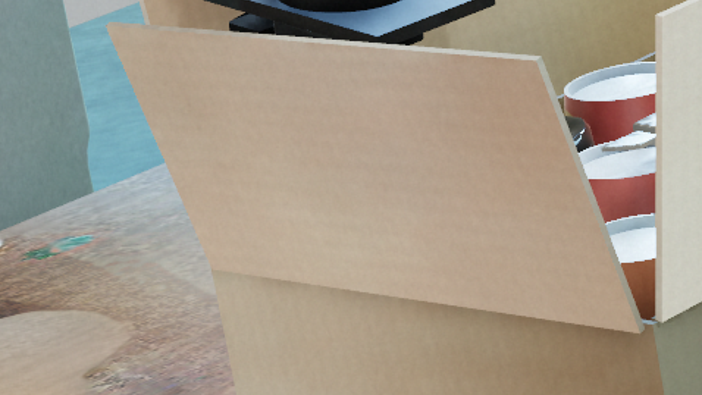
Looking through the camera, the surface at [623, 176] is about 1.52 m away.
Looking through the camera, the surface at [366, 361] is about 1.48 m away.
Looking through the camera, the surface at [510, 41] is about 1.65 m away.
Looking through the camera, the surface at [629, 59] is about 1.70 m away.
